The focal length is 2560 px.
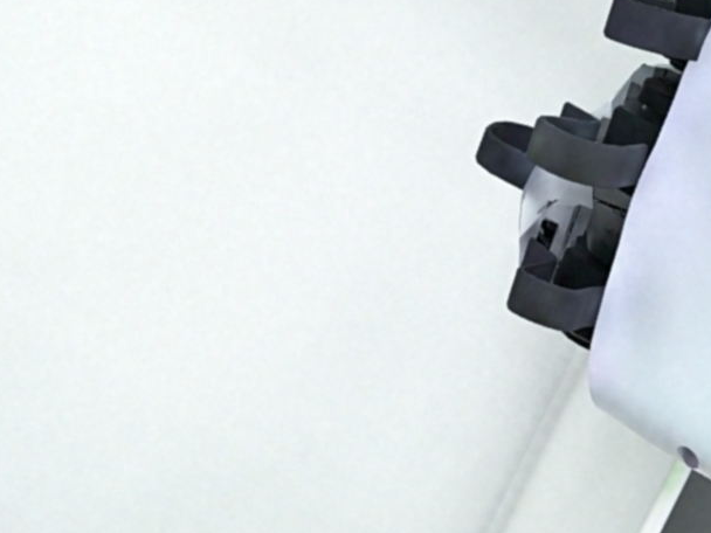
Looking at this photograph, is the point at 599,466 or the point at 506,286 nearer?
the point at 599,466

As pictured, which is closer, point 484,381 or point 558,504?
point 558,504

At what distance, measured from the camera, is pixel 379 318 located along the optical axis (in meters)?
0.551

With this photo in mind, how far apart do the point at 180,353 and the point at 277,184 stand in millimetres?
44

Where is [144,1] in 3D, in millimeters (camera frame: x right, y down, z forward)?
(-46, -57, 556)

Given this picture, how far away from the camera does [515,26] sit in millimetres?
576

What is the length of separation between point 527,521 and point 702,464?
180 mm

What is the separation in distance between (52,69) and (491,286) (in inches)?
4.17

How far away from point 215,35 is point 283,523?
10.7 cm

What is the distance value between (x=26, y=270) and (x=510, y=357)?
106 mm

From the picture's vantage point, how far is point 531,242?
367 millimetres

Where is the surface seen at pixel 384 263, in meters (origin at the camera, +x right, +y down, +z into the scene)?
(0.006, -0.001, 0.555)

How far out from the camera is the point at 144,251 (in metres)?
0.542

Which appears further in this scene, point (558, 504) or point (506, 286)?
point (506, 286)

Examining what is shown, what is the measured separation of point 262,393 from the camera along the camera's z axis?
1.775 feet

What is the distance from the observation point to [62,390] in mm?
531

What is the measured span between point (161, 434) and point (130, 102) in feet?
0.237

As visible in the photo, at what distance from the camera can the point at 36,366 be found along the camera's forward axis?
1.741 feet

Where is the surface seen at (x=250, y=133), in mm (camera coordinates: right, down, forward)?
(-23, -29, 554)

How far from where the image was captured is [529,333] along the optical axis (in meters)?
0.559

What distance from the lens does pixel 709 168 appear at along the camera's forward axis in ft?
1.114
